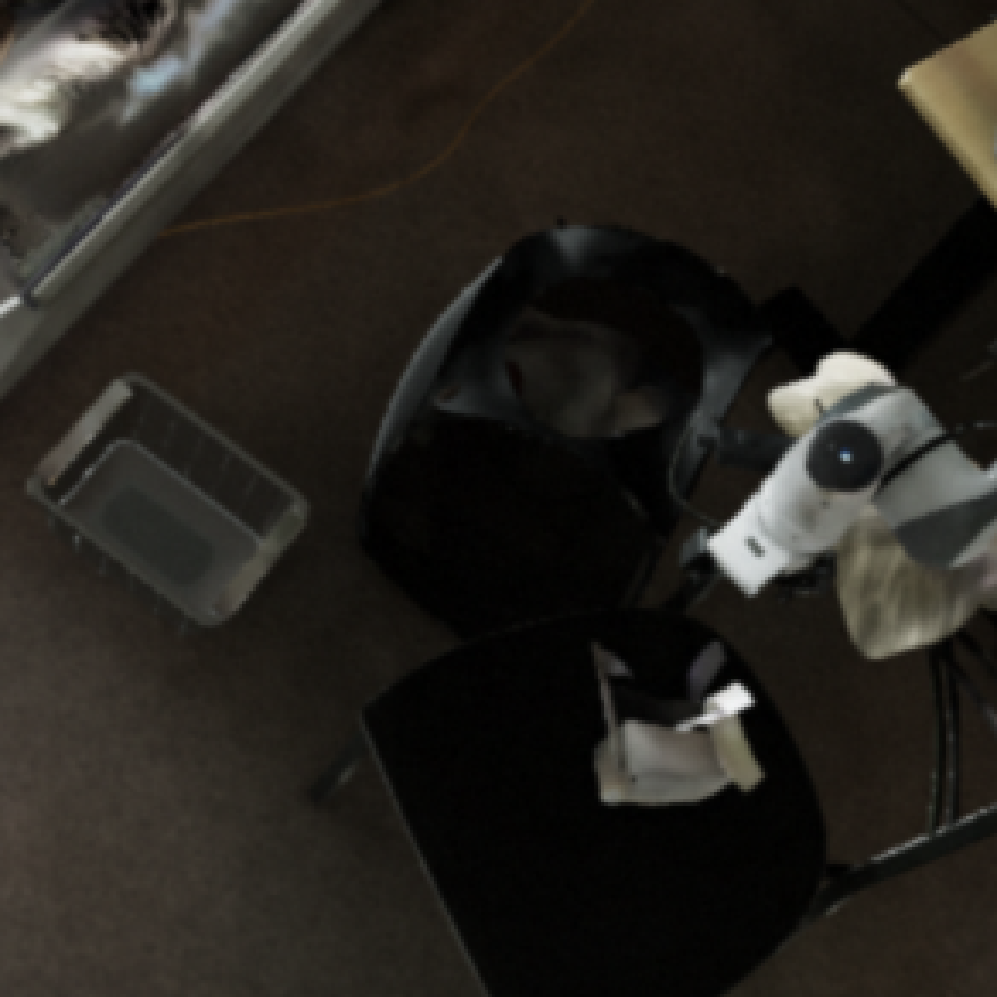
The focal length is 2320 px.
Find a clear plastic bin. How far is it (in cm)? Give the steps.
Position in the image: (148, 513)
Opposite edges: (69, 430), (258, 577)
Size in pixels = √((258 − 69)² + (577 − 430)²) = 239 px
True size ≈ 31.2 cm
Distance from the camera = focal length × true size / size in pixels = 2320 × 31.2 / 239 = 302.9 cm
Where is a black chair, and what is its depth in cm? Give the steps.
Position in the image: (500, 769)
Opposite edges: (624, 608), (805, 928)
Size in pixels = √((805 − 624)² + (928 − 608)²) = 368 px
True size ≈ 40.7 cm
Distance from the camera = focal length × true size / size in pixels = 2320 × 40.7 / 368 = 256.6 cm
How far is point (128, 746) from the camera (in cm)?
300.0
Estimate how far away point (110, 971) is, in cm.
286.7
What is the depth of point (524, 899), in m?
2.54
